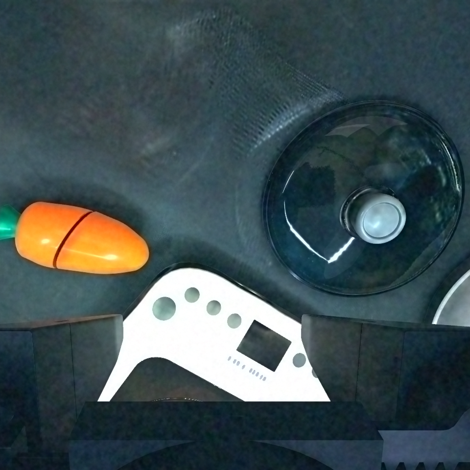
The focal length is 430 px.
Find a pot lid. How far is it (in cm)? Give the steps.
Location: (402, 179)
Edge pixels: (290, 274), (439, 124)
Size in pixels = √((439 - 290)² + (274 - 124)²) = 211 px
True size ≈ 11.4 cm
Depth = focal length × true size / size in pixels = 430 × 11.4 / 211 = 23.2 cm
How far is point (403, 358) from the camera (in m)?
0.101
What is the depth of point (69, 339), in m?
0.120
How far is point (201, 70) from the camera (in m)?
0.225
